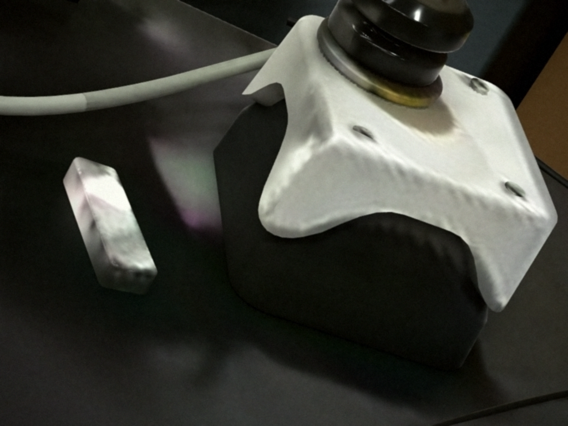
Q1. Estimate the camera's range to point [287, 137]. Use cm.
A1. 47.1 centimeters

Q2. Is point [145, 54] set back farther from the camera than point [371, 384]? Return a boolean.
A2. True

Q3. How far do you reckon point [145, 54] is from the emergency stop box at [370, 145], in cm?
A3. 12.6 centimeters

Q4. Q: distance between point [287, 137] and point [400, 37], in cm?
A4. 4.2 centimeters

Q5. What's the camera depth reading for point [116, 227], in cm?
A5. 45.9 centimeters

